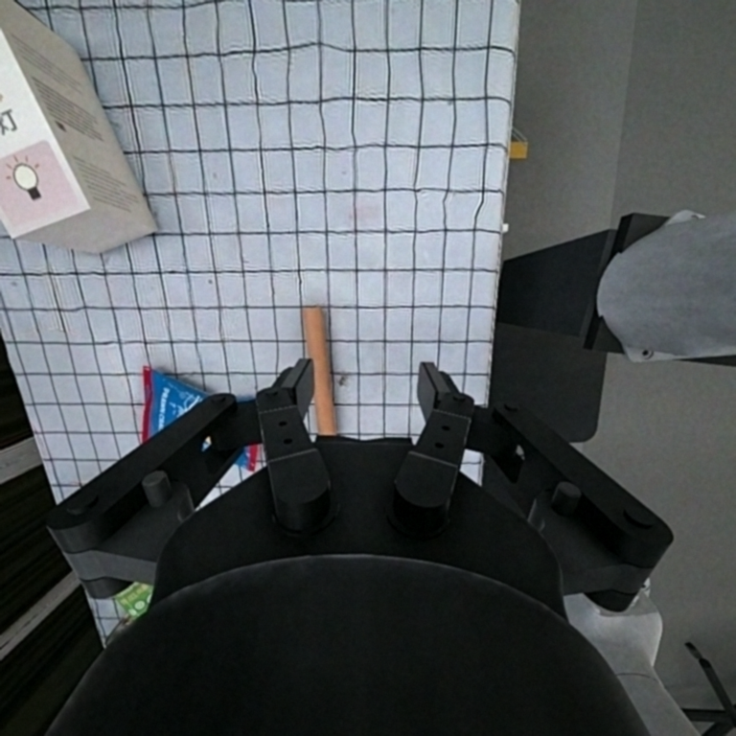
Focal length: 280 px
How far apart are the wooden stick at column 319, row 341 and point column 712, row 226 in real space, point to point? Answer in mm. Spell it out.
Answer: four hundred thirty-seven millimetres
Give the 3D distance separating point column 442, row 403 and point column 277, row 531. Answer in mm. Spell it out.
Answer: seventy-one millimetres
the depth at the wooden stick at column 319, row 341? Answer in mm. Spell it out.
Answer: three hundred seventy-eight millimetres
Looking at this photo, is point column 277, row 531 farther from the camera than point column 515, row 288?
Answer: no
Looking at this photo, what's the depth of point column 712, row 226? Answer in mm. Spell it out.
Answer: two hundred eighty-nine millimetres
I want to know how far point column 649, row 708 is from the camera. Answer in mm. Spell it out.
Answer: three hundred nine millimetres
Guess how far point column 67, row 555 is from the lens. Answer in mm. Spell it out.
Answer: sixty-two millimetres
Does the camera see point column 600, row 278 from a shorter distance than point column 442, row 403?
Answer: no
